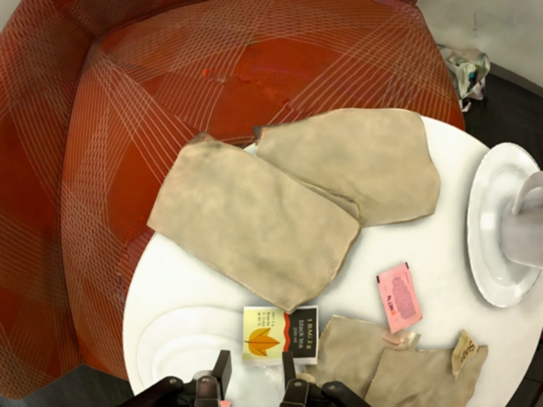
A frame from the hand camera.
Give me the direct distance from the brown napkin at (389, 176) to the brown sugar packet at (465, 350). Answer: It's about 0.219 m.
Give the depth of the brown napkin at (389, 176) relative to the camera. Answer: 0.190 m from the camera.
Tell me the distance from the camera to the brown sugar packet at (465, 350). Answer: The brown sugar packet at (465, 350) sits about 0.170 m away.
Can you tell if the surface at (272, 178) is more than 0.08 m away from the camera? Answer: yes
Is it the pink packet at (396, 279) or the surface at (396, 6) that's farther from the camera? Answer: The more distant is the surface at (396, 6).
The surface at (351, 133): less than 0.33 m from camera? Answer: yes
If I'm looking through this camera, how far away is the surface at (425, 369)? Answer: Maybe 0.175 m.
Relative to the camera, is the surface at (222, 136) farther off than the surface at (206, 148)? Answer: yes
